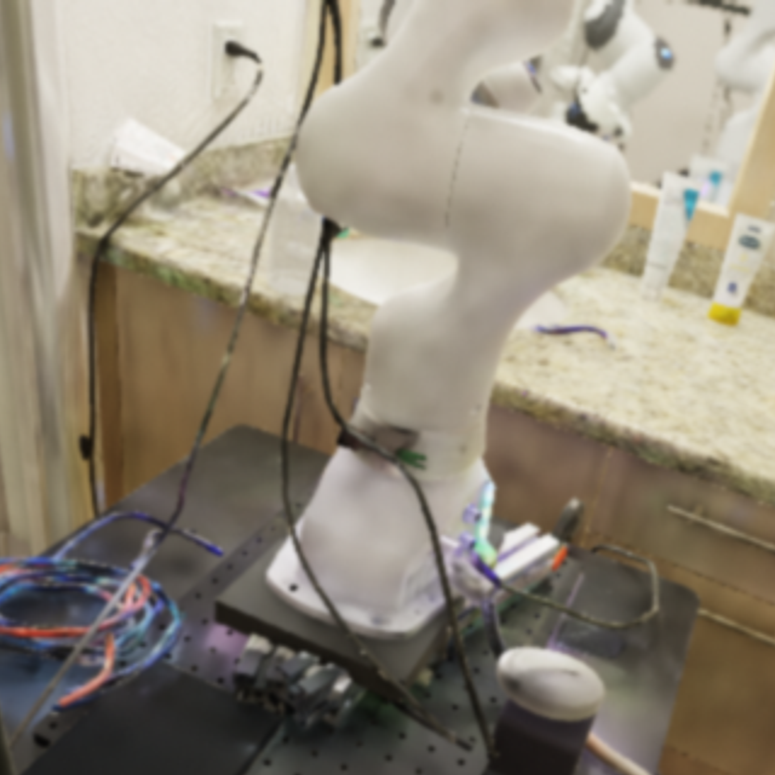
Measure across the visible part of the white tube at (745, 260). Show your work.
Physical size ≈ 13.5 cm
Edge pixels: (732, 307), (757, 218)
Apparent size = √((757 − 732)² + (307 − 218)²) = 92 px
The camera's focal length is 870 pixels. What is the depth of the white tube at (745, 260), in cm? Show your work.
Depth = focal length × physical size ÷ apparent size = 870 × 13.5 ÷ 92 = 127.7 cm
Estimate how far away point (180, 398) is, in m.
1.348
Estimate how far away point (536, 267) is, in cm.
64.1
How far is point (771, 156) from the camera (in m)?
1.329
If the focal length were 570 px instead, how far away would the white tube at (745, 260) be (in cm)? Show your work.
Depth = focal length × physical size ÷ apparent size = 570 × 13.5 ÷ 92 = 83.6 cm
